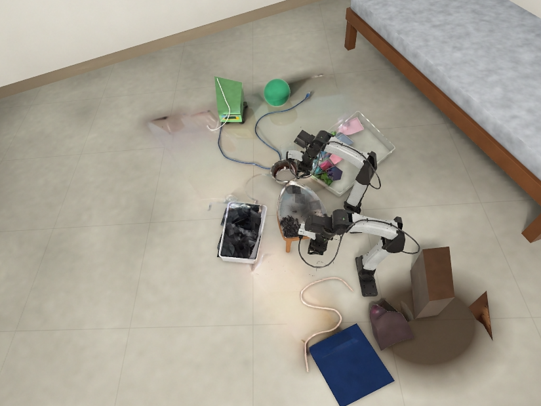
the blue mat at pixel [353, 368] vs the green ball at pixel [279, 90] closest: The blue mat
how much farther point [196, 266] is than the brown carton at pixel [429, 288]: 0.36 meters
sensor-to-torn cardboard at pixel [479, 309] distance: 1.65 meters
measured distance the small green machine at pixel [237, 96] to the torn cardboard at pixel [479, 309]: 1.84 meters
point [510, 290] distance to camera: 1.69 meters
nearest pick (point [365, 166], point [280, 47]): Point [365, 166]
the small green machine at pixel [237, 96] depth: 2.44 meters
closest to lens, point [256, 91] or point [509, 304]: Point [509, 304]
